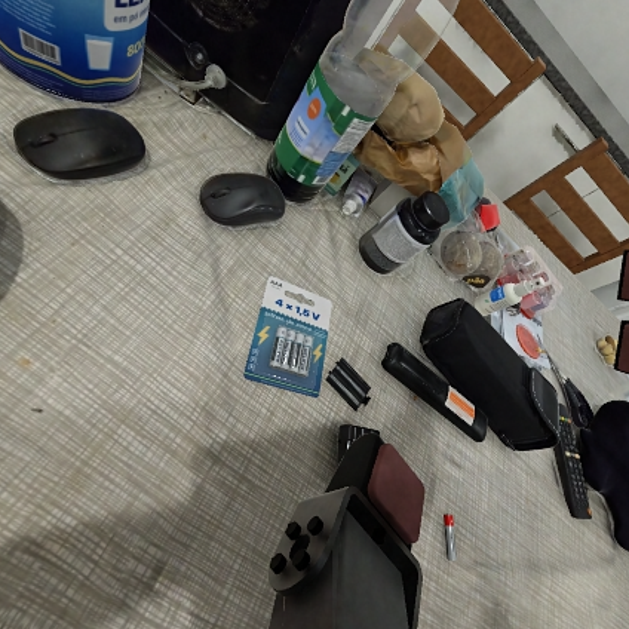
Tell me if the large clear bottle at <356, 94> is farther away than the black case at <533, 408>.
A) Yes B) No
B)
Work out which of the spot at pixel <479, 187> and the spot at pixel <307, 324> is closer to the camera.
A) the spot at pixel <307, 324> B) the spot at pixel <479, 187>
A)
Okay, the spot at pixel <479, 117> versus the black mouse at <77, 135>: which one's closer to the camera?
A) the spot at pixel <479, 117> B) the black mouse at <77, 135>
B)
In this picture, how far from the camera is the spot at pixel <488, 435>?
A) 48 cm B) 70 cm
A)
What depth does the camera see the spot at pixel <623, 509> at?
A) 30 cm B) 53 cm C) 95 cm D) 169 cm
B)
